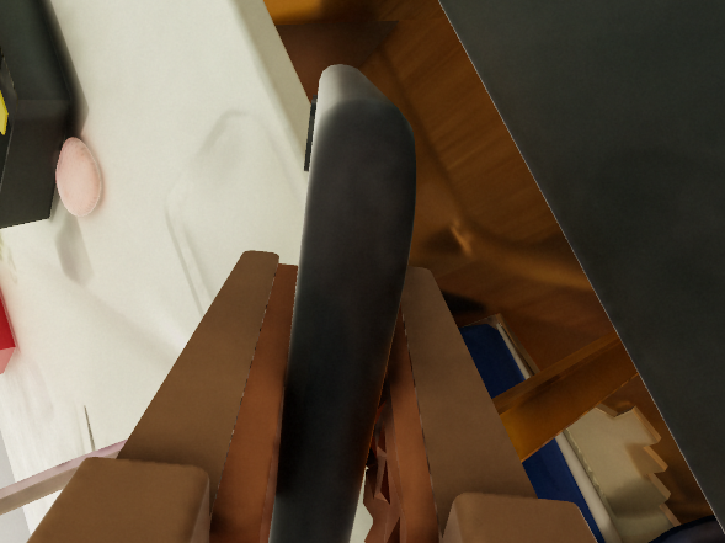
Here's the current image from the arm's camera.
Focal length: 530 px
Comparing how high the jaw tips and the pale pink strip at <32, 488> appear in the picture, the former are higher.
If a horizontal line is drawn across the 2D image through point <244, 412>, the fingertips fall above it.
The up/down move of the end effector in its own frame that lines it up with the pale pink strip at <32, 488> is 10.9 centimeters down.
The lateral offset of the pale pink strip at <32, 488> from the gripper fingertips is 9.9 centimeters to the left.
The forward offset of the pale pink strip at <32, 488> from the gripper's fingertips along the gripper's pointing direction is 6.4 centimeters.
